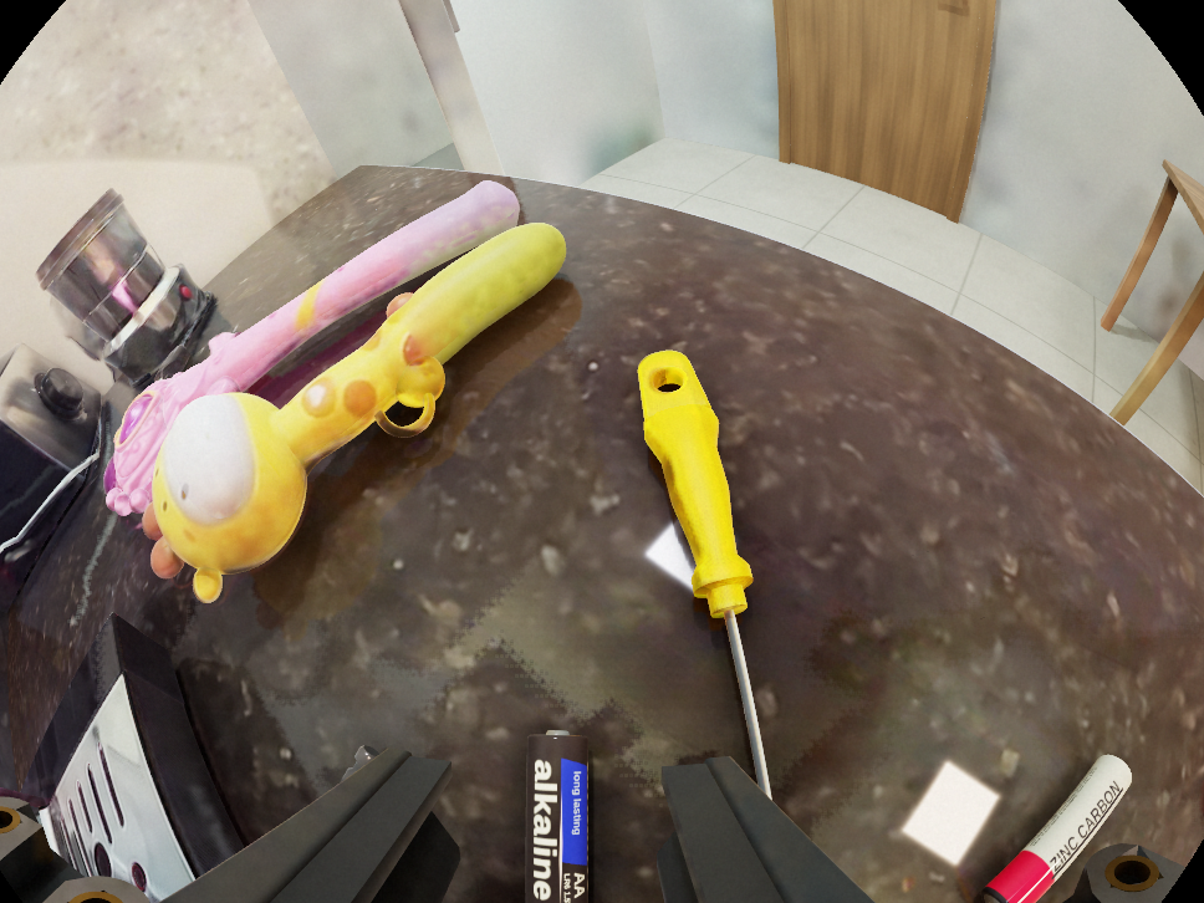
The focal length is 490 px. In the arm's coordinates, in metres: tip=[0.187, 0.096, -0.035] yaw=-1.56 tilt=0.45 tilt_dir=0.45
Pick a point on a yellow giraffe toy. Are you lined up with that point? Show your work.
Yellow giraffe toy: at (202, 470)
Where the gripper would land: (595, 800)
Offset right in the image ~ -0.113 m
Offset up in the image ~ 0.076 m
Image right, in the arm's axes = (cos(yaw), sin(yaw)) = (cos(-1.56), sin(-1.56)) = (0.011, -1.000)
Image up, in the arm's axes = (-sin(yaw), cos(yaw)) = (1.000, 0.011)
Move = offset right * image right + offset up * image up = -0.113 * (0.011, -1.000) + 0.076 * (1.000, 0.011) = (0.075, 0.114) m
Goal = tip + move = (0.187, 0.096) + (0.075, 0.114) = (0.262, 0.210) m
Distance to move = sqrt(0.075**2 + 0.114**2) = 0.136 m
Lined up (within 0.02 m)? 0.136 >= 0.02, so no
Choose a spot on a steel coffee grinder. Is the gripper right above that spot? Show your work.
Steel coffee grinder: at (111, 270)
Where the gripper would land: (595, 800)
Offset right in the image ~ -0.351 m
Offset up in the image ~ 0.259 m
Image right, in the arm's axes = (cos(yaw), sin(yaw)) = (cos(-1.56), sin(-1.56)) = (0.011, -1.000)
Image up, in the arm's axes = (-sin(yaw), cos(yaw)) = (1.000, 0.011)
Move = offset right * image right + offset up * image up = -0.351 * (0.011, -1.000) + 0.259 * (1.000, 0.011) = (0.255, 0.354) m
Goal = tip + move = (0.187, 0.096) + (0.255, 0.354) = (0.442, 0.450) m
Distance to move = sqrt(0.255**2 + 0.354**2) = 0.436 m
Lined up (within 0.02 m)? 0.436 >= 0.02, so no
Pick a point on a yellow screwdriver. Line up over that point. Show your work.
Yellow screwdriver: at (677, 432)
Where the gripper would land: (595, 800)
Offset right in the image ~ 0.025 m
Offset up in the image ~ 0.094 m
Image right, in the arm's axes = (cos(yaw), sin(yaw)) = (cos(-1.56), sin(-1.56)) = (0.011, -1.000)
Image up, in the arm's axes = (-sin(yaw), cos(yaw)) = (1.000, 0.011)
Move = offset right * image right + offset up * image up = 0.025 * (0.011, -1.000) + 0.094 * (1.000, 0.011) = (0.094, -0.024) m
Goal = tip + move = (0.187, 0.096) + (0.094, -0.024) = (0.281, 0.072) m
Distance to move = sqrt(0.094**2 + (-0.024)**2) = 0.097 m
Lined up already (within 0.02 m)? 0.097 >= 0.02, so no
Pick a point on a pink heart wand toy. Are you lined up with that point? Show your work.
Pink heart wand toy: at (401, 255)
Where the gripper would land: (595, 800)
Offset right in the image ~ -0.090 m
Offset up in the image ~ 0.211 m
Image right, in the arm's axes = (cos(yaw), sin(yaw)) = (cos(-1.56), sin(-1.56)) = (0.011, -1.000)
Image up, in the arm's axes = (-sin(yaw), cos(yaw)) = (1.000, 0.011)
Move = offset right * image right + offset up * image up = -0.090 * (0.011, -1.000) + 0.211 * (1.000, 0.011) = (0.210, 0.092) m
Goal = tip + move = (0.187, 0.096) + (0.210, 0.092) = (0.397, 0.188) m
Distance to move = sqrt(0.210**2 + 0.092**2) = 0.229 m
Lined up (within 0.02 m)? 0.229 >= 0.02, so no
